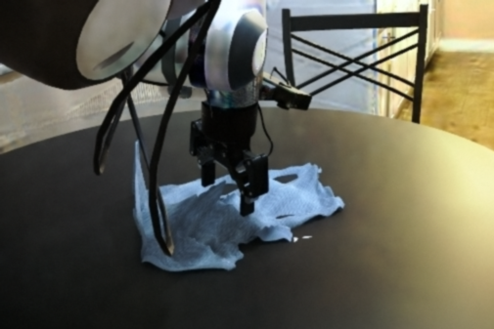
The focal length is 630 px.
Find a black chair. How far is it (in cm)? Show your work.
Location: (290, 22)
Edges: (284, 63), (424, 63)
Size in pixels = 424 − 284 = 140 px
Real size ≈ 42.6 cm
Depth = focal length × real size ÷ size in pixels = 630 × 42.6 ÷ 140 = 191.7 cm
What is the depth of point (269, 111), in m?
1.437
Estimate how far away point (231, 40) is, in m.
0.661
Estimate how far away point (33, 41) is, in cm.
27.6
